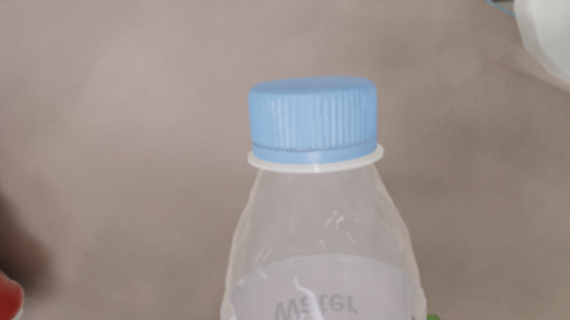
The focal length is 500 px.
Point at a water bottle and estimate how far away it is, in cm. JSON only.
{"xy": [345, 294], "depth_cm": 11.3}
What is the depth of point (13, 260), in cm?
25.6
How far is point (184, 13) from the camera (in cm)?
21.7
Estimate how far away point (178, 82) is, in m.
0.23
